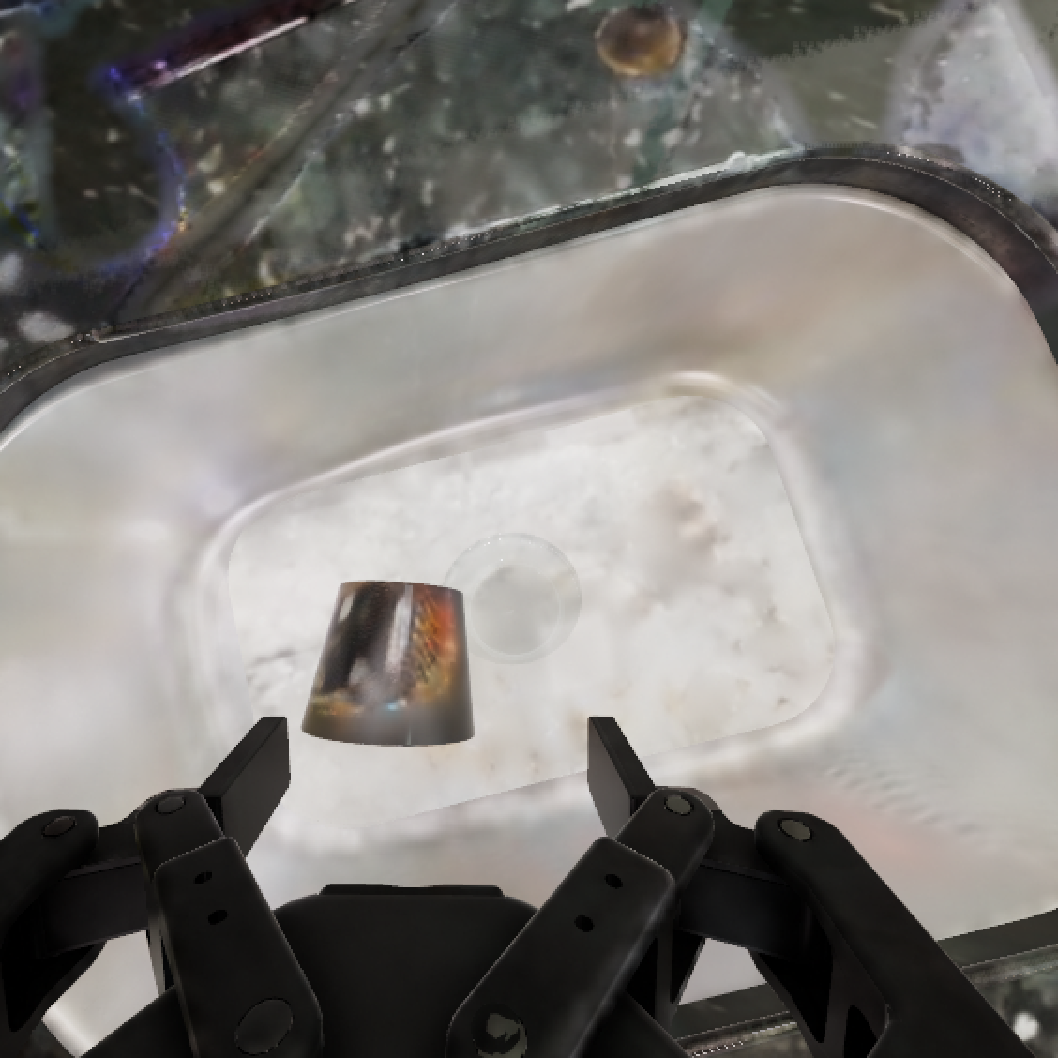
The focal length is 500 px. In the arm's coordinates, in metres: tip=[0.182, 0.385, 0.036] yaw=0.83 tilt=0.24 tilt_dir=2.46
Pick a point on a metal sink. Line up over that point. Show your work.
Metal sink: at (955, 441)
Spot straight below the gripper: (456, 673)
Gap right in the image ≈ 0.247 m
Gap up in the image ≈ 0.115 m
Image right, in the arm's axes = (cos(yaw), sin(yaw)) = (cos(0.83), sin(0.83)) = (0.675, 0.738)
Image up, in the arm's axes = (-sin(yaw), cos(yaw)) = (-0.738, 0.675)
Move = gap right × image right + gap up × image up = 0.247 × (0.675, 0.738) + 0.115 × (-0.738, 0.675) = (0.082, 0.260) m
Target = tip + move = (0.182, 0.385) + (0.082, 0.260) = (0.264, 0.645) m
Length of the move = √(0.082² + 0.260²) = 0.273 m
Lined up already (within 0.02 m)? 0.273 ≥ 0.02, so no
